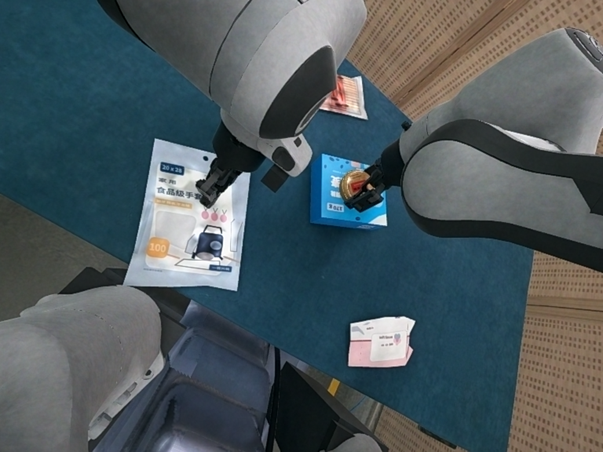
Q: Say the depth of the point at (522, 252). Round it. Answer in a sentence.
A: I'd estimate 0.80 m.
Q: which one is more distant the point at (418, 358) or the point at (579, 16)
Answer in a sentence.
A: It's the point at (579, 16).
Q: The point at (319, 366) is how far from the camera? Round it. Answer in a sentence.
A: The point at (319, 366) sits about 0.46 m away.
